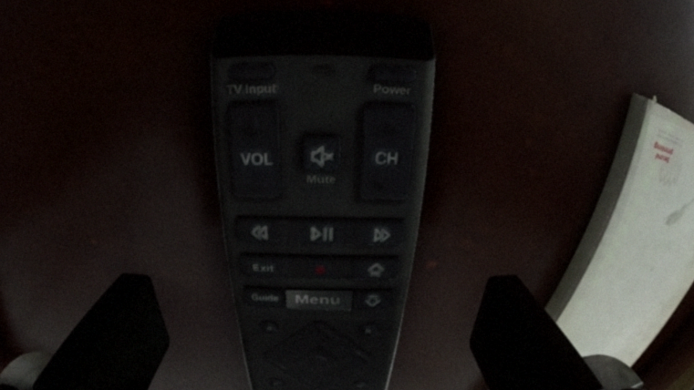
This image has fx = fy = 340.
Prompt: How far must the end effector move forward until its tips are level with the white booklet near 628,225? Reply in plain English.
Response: The along-axis distance from the fingertips to the white booklet near 628,225 works out to 9 millimetres.

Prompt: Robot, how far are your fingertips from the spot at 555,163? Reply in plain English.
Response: From the fingertips, the distance to the spot at 555,163 comes to 77 millimetres.

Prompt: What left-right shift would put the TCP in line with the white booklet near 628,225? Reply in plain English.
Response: Compared with the fingertips, the white booklet near 628,225 sits off to the side by 108 millimetres to the right.

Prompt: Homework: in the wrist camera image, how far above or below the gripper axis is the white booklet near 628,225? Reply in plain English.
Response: The TCP, moving up or down in the tool frame to center on the white booklet near 628,225, needs to go 11 millimetres up.

